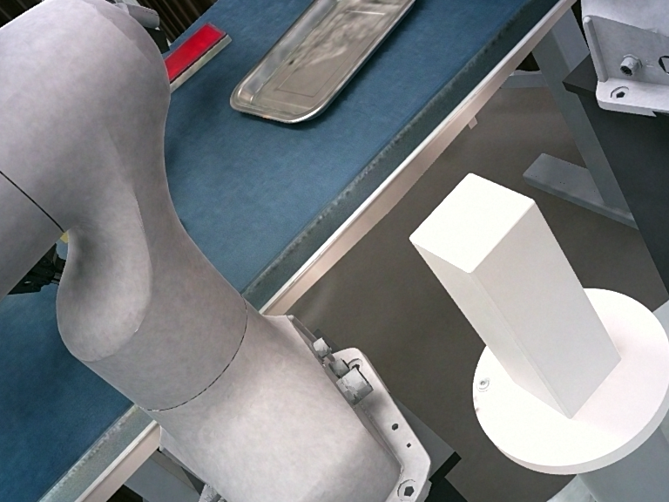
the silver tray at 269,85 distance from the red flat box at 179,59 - 225 millimetres
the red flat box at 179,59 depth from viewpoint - 1310 millimetres
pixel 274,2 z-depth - 1302 millimetres
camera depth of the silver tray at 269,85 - 1150 millimetres
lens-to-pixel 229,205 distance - 1025 millimetres
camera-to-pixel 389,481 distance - 645 millimetres
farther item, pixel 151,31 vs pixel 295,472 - Pixel 151,31
